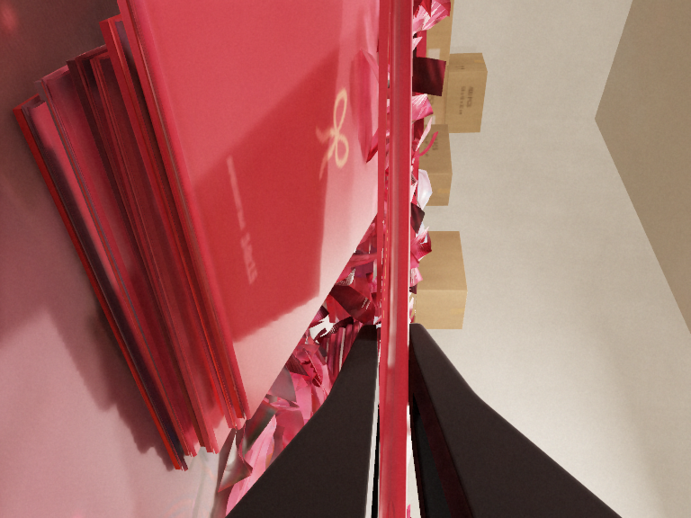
quick q: the spot at (174,159) farther from cam than the spot at (418,59)?
A. Yes
B. No
B
quick q: the spot at (309,22) farther from cam than the red paper gift bag at pixel (394,449)?
A. Yes
B. No
A
quick q: the spot at (275,437) farther from cam than the spot at (205,432)?
A. Yes
B. No
A
quick q: the spot at (140,228) farther from cam than the spot at (260,437)?
A. Yes
B. No
B
Distance of the red paper gift bag at pixel (394,449) relative to the spot at (418,59)?
A. 45.0 cm
B. 30.0 cm
B
Based on this photo, what's the distance between the spot at (205,432) and the spot at (309,22)?
A. 14.2 cm
B. 30.6 cm
A
